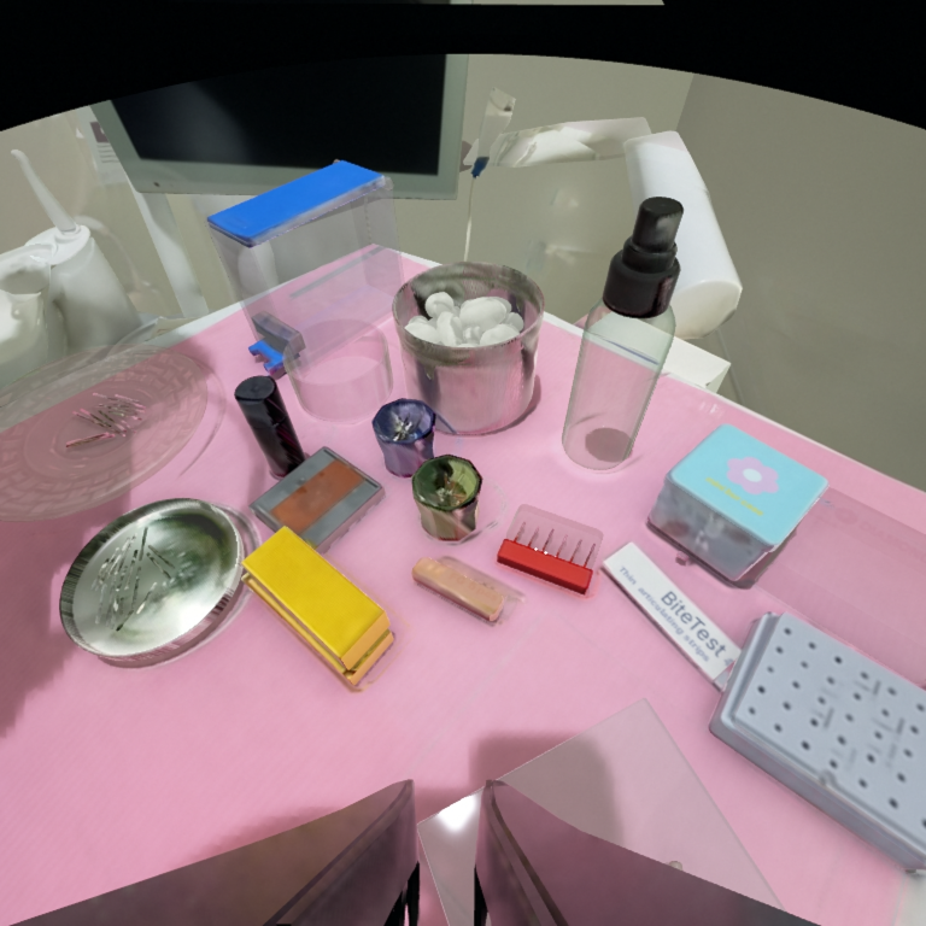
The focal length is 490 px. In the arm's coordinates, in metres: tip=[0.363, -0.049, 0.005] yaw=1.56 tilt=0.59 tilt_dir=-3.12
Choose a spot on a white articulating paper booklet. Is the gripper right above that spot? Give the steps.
White articulating paper booklet: at (713, 649)
Where the gripper would land: (462, 839)
Error right in the picture ≈ 0.098 m
Error up in the picture ≈ 0.058 m
Picture right, in the arm's axes = (cos(yaw), sin(yaw)) = (cos(1.56), sin(1.56)) = (0.011, 1.000)
Picture up, in the arm's axes = (-sin(yaw), cos(yaw)) = (-1.000, 0.011)
Move = error right × picture right + error up × picture up = 0.098 × (0.011, 1.000) + 0.058 × (-1.000, 0.011) = (-0.057, 0.099) m
Target = tip + move = (0.363, -0.049) + (-0.057, 0.099) = (0.306, 0.050) m
Length of the move = √((-0.057)² + 0.099²) = 0.114 m
Lined up (within 0.02 m)? 0.114 ≥ 0.02, so no
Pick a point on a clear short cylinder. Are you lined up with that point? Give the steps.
Clear short cylinder: at (341, 371)
Where the gripper would land: (462, 839)
Error right in the picture ≈ -0.072 m
Error up in the picture ≈ 0.226 m
Picture right, in the arm's axes = (cos(yaw), sin(yaw)) = (cos(1.56), sin(1.56)) = (0.011, 1.000)
Picture up, in the arm's axes = (-sin(yaw), cos(yaw)) = (-1.000, 0.011)
Move = error right × picture right + error up × picture up = -0.072 × (0.011, 1.000) + 0.226 × (-1.000, 0.011) = (-0.227, -0.070) m
Target = tip + move = (0.363, -0.049) + (-0.227, -0.070) = (0.136, -0.119) m
Length of the move = √((-0.227)² + (-0.070)²) = 0.238 m
Lined up (within 0.02 m)? 0.238 ≥ 0.02, so no
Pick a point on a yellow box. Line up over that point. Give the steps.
Yellow box: at (270, 570)
Where the gripper would land: (462, 839)
Error right in the picture ≈ -0.075 m
Error up in the picture ≈ 0.084 m
Picture right, in the arm's axes = (cos(yaw), sin(yaw)) = (cos(1.56), sin(1.56)) = (0.011, 1.000)
Picture up, in the arm's axes = (-sin(yaw), cos(yaw)) = (-1.000, 0.011)
Move = error right × picture right + error up × picture up = -0.075 × (0.011, 1.000) + 0.084 × (-1.000, 0.011) = (-0.085, -0.074) m
Target = tip + move = (0.363, -0.049) + (-0.085, -0.074) = (0.278, -0.123) m
Length of the move = √((-0.085)² + (-0.074)²) = 0.113 m
Already lined up (within 0.02 m)? 0.113 ≥ 0.02, so no
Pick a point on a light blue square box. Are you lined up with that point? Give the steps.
Light blue square box: at (740, 492)
Where the gripper would land: (462, 839)
Error right in the picture ≈ 0.113 m
Error up in the picture ≈ 0.108 m
Picture right, in the arm's axes = (cos(yaw), sin(yaw)) = (cos(1.56), sin(1.56)) = (0.011, 1.000)
Picture up, in the arm's axes = (-sin(yaw), cos(yaw)) = (-1.000, 0.011)
Move = error right × picture right + error up × picture up = 0.113 × (0.011, 1.000) + 0.108 × (-1.000, 0.011) = (-0.107, 0.114) m
Target = tip + move = (0.363, -0.049) + (-0.107, 0.114) = (0.256, 0.065) m
Length of the move = √((-0.107)² + 0.114²) = 0.156 m
Lined up (within 0.02 m)? 0.156 ≥ 0.02, so no
